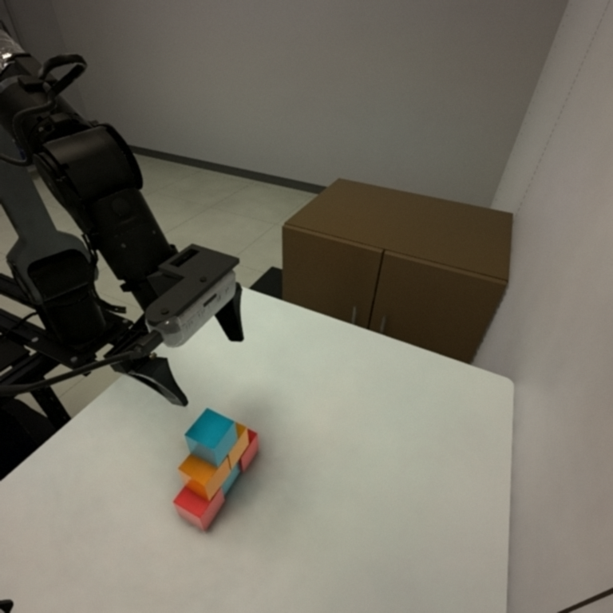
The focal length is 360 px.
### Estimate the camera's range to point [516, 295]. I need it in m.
0.820 meters

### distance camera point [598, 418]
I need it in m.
0.327 meters

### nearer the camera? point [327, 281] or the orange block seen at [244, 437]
The orange block seen at [244, 437]

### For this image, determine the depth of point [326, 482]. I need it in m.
0.474 meters

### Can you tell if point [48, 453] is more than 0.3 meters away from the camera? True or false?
True

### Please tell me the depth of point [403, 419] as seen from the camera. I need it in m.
0.553 meters

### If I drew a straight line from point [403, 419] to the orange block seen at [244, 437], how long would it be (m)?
0.250 meters

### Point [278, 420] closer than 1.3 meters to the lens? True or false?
True

